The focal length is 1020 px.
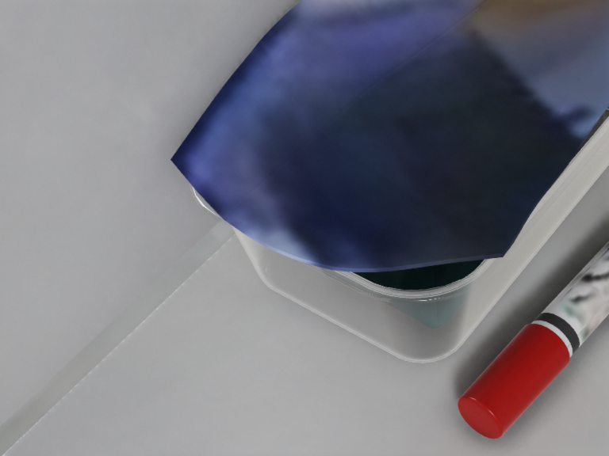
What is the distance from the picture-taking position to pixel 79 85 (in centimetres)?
30.5

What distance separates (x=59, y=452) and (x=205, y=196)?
9.7 centimetres

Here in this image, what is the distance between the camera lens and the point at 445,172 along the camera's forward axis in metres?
0.319

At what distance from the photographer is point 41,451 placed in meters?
0.332

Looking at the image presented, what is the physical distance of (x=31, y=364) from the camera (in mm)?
336

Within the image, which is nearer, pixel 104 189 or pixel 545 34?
pixel 104 189

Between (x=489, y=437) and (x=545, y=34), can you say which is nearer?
(x=489, y=437)

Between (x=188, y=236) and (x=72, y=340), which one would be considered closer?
(x=72, y=340)

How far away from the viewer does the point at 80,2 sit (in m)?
0.293

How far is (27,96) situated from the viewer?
0.955ft

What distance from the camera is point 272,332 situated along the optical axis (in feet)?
1.161

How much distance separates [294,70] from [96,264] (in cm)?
9.3

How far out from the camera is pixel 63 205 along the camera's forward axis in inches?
12.57

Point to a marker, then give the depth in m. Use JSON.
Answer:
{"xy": [581, 301], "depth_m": 0.324}

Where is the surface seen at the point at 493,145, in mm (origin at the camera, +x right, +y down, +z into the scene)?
(60, -26, 323)

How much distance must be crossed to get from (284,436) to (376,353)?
0.043 m

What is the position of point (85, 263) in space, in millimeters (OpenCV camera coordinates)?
(-73, 12, 338)

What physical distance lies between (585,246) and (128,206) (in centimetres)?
16.1
